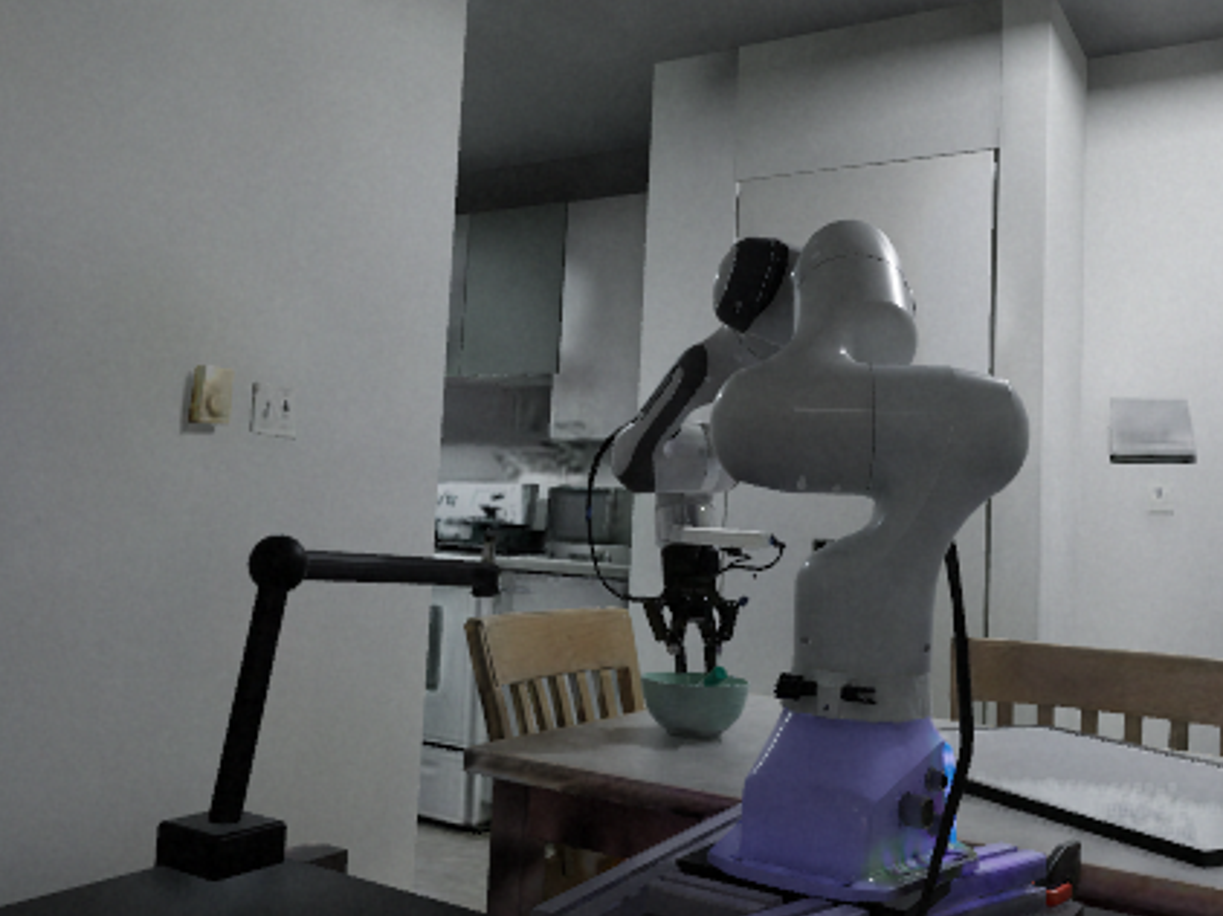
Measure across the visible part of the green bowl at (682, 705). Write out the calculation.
Physical size ≈ 13.0 cm
Opposite edges: (646, 705), (744, 705)
Size in the image = 744 − 646 = 98 px
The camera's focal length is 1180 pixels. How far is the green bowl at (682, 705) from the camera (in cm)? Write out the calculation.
Distance = focal length × physical size / size in the image = 1180 × 13.0 / 98 = 156.5 cm
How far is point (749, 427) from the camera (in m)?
0.950
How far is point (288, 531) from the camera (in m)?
2.326
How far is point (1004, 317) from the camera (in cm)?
307.3
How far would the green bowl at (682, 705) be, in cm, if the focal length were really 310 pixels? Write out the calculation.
Distance = focal length × physical size / size in the image = 310 × 13.0 / 98 = 41.1 cm
